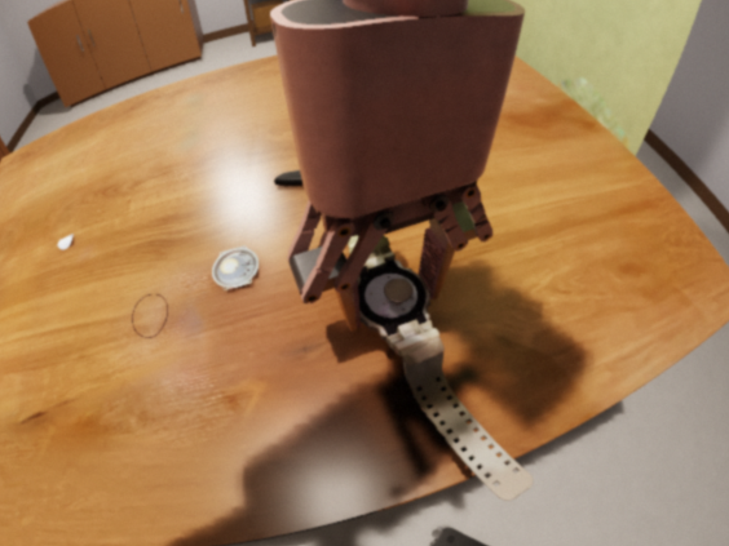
Given the spot at pixel [263, 354] and the spot at pixel [640, 523], return the one closer to the camera. spot at pixel [263, 354]
So is the white strap watch at pixel [387, 287] further from the camera than 10 cm, would you say? Yep
Please tell me the depth of the spot at pixel [193, 515] as seen from the camera. Answer in cm. 21.0
Range to the spot at pixel [579, 167], in cm? 40.6
